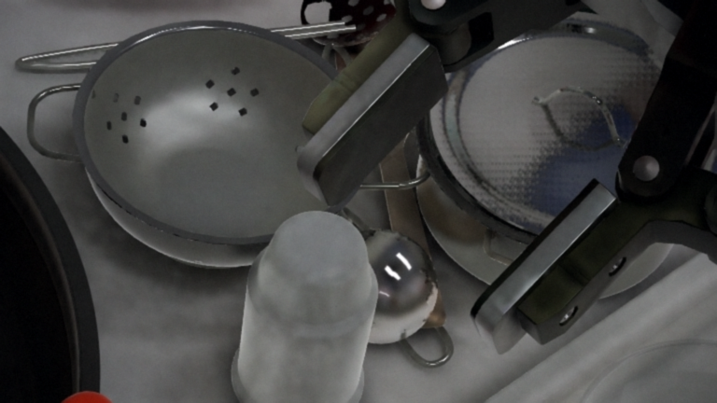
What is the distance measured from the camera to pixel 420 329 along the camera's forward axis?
834mm

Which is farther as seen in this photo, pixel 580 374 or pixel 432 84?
pixel 580 374

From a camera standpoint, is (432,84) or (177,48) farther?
(177,48)

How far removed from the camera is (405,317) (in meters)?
0.817

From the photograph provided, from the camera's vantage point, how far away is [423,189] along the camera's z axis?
852 millimetres

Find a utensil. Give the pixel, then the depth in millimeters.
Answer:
(451,347), 827 millimeters

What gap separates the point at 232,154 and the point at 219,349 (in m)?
0.076

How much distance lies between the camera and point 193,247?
31.53 inches

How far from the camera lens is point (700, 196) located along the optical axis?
1.684 ft

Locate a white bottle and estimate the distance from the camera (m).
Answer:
[274,354], 0.776 m

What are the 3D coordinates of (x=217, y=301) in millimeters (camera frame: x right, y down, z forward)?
(-46, 33, 832)

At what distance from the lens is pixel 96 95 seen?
83.8 centimetres

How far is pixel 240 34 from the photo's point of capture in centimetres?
85.6

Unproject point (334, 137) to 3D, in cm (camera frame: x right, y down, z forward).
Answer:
(-0.5, -1.3, 52.5)

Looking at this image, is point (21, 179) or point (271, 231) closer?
point (21, 179)

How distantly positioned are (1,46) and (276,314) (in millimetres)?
183

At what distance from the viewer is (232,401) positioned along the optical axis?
2.649 feet

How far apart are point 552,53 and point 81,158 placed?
0.554ft

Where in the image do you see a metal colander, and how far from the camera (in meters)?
(179, 176), 0.851 meters
